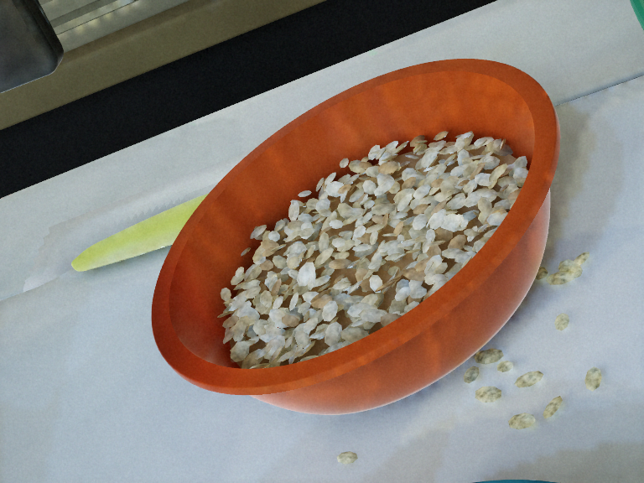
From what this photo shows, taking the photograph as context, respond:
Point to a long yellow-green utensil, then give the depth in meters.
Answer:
[162,223], 0.467 meters

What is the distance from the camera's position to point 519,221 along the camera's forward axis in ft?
0.98

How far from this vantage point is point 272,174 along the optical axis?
38.1cm

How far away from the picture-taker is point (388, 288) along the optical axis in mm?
332

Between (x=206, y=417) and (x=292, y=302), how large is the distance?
0.164 feet

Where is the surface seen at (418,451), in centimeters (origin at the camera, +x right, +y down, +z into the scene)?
(2.3, 5.0, 31.6)

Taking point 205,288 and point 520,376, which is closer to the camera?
point 520,376

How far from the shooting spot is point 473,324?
30.7 cm

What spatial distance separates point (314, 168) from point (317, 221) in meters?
0.02

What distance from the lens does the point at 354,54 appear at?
84.8cm

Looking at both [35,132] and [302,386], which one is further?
[35,132]

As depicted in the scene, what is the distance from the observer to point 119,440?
0.38m

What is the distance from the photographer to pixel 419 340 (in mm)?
300

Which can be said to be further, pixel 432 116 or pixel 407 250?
pixel 432 116

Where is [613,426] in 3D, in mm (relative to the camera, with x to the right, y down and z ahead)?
(65, 41, 293)

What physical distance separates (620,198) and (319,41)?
0.51 meters

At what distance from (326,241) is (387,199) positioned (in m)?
0.02

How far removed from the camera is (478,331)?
1.017 ft
